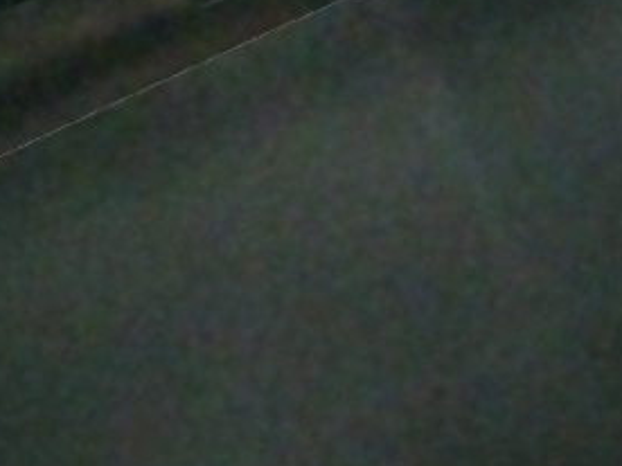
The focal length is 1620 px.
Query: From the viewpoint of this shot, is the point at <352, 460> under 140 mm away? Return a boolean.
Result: False
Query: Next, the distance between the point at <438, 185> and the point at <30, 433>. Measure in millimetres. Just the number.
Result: 70
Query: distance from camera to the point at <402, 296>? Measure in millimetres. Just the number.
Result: 236
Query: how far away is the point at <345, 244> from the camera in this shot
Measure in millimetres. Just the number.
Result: 240
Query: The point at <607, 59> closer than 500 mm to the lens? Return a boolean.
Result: True
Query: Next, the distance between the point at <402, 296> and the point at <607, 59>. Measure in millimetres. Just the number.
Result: 51
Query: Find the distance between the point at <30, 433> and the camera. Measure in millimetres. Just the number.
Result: 232
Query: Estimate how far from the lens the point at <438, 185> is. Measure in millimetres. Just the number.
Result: 243
